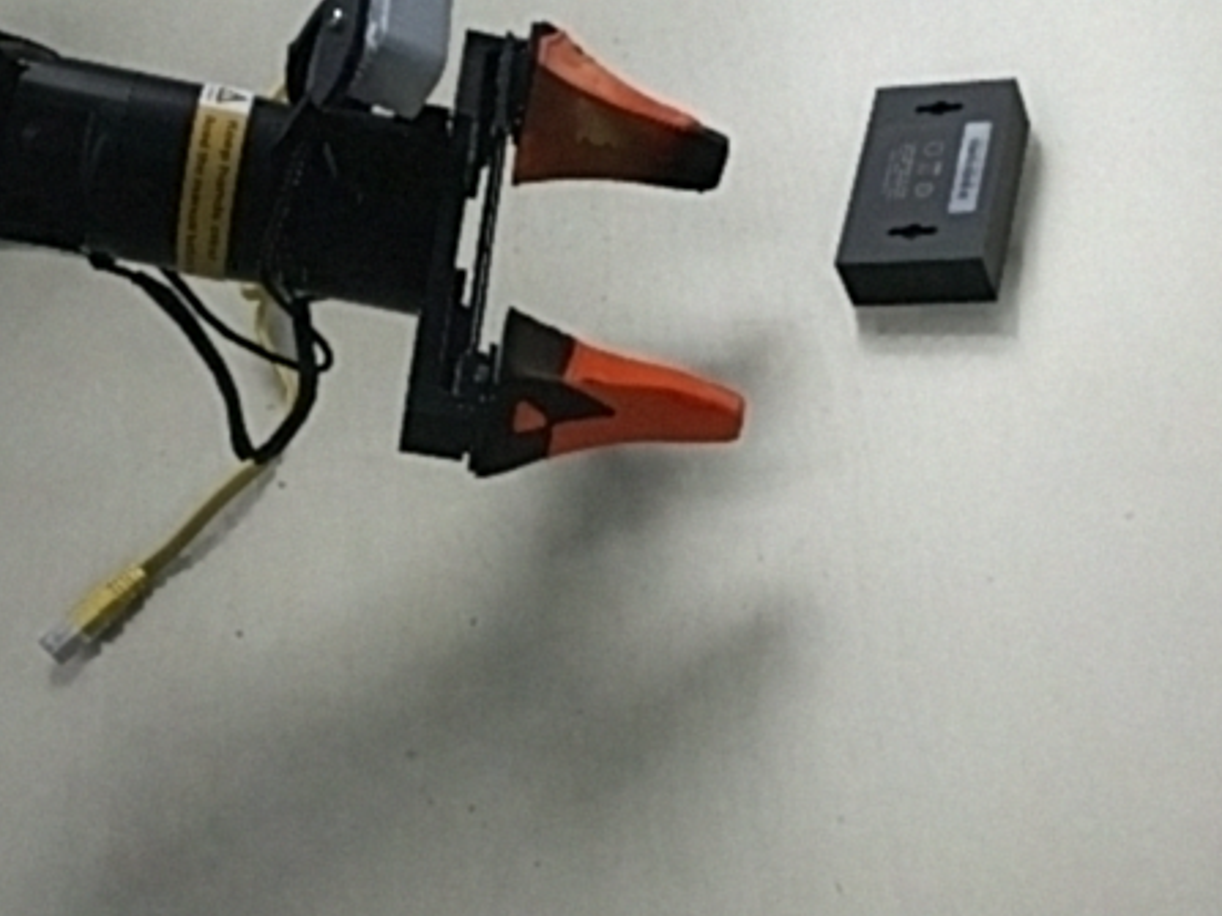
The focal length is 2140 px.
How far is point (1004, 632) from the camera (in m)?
0.646
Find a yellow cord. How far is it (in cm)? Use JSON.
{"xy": [80, 616], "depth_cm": 73.4}
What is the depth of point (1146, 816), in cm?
60.0
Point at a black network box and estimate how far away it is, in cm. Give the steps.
Location: (963, 190)
Endpoints: (853, 176), (1014, 206)
Apparent size = √((1014 - 853)² + (206 - 176)²) = 164 px
Real size ≈ 5.6 cm
Depth = focal length × real size / apparent size = 2140 × 5.6 / 164 = 73.1 cm
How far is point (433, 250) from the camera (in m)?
0.628
